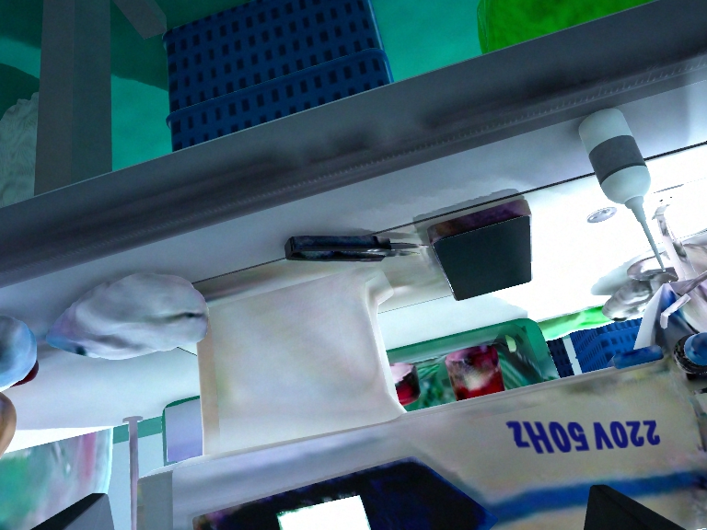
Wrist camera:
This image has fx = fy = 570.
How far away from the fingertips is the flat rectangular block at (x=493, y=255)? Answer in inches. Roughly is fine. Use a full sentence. The distance from the fingertips to the flat rectangular block at (x=493, y=255) is 15in.
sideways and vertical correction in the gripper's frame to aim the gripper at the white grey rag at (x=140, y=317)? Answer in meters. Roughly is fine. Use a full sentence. In gripper coordinates, pointing the fingers straight at the white grey rag at (x=140, y=317) calls for a shift of 0.15m left and 0.09m down.
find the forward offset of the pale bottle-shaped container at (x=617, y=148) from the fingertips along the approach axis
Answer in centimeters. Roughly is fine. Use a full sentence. The gripper's remaining advance to be level with the pale bottle-shaped container at (x=617, y=148) is 22cm.
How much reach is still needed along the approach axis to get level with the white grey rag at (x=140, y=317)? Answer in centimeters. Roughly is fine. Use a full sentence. Measured along the approach axis, the fingertips are short of the white grey rag at (x=140, y=317) by 29cm.
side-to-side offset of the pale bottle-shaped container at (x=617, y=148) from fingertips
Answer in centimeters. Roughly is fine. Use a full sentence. Taken left-right from the claw, the pale bottle-shaped container at (x=617, y=148) is located 15cm right.
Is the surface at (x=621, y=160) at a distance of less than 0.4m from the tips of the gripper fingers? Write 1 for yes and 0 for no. 1
